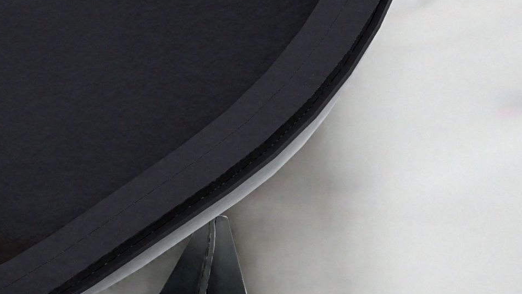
Which way, and how far, should the hand shift sideways to be centered on pixel column 54, row 8?
A) 4.7 cm to the right
B) 4.7 cm to the left
B)
Tell me the sideways offset of pixel column 107, row 74 relative to the end effector.
A) 2.9 cm to the right
B) 2.9 cm to the left
B)
Check whether pixel column 132, row 156 lies right of the TCP.
A) No
B) Yes
A)
